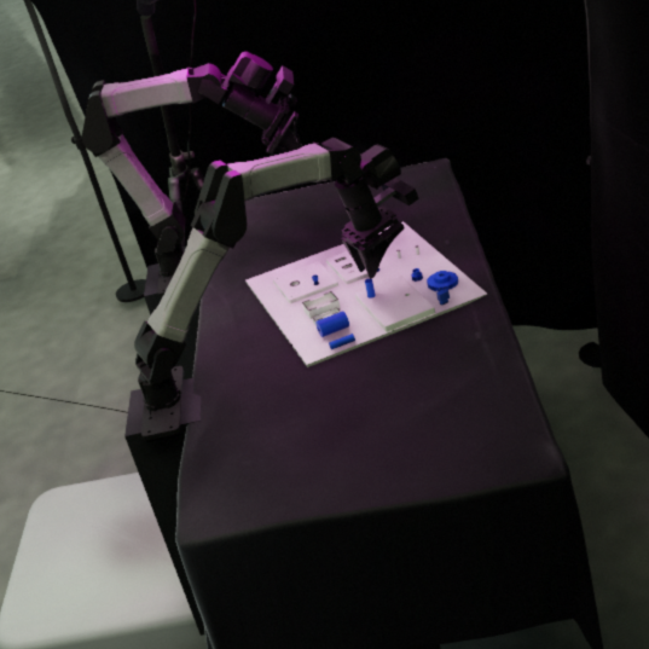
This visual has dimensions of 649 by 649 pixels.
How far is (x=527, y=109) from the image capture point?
2.797 meters

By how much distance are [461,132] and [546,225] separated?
370 mm

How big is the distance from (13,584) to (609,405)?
62.76 inches

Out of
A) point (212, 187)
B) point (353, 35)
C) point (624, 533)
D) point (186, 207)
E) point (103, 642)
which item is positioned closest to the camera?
point (212, 187)

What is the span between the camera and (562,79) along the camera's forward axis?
8.846 ft

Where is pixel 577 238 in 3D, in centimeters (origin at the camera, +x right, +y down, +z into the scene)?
(72.8, -24.8, 298.2)

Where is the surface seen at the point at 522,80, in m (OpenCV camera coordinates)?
(0.528, -0.651, 2.746)

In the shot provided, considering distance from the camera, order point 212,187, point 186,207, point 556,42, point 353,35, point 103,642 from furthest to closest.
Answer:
1. point 186,207
2. point 353,35
3. point 556,42
4. point 103,642
5. point 212,187

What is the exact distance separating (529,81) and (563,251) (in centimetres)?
53.5

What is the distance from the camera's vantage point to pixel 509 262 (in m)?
3.111

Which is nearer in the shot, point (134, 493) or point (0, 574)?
point (134, 493)

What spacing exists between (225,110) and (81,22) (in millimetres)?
517

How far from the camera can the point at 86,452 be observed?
3107 mm

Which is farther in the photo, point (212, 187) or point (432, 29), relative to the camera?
point (432, 29)

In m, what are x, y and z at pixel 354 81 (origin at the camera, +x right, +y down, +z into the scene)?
(0.086, -0.691, 2.922)

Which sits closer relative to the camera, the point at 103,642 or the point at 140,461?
the point at 140,461

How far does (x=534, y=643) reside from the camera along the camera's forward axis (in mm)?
2229

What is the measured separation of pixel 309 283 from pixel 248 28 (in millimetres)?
1130

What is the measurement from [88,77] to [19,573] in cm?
158.6

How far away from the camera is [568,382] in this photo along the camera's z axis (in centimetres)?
293.7

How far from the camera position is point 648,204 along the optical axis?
2.275 metres

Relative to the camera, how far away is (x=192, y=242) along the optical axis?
181.9 centimetres

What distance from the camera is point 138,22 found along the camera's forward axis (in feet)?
10.076
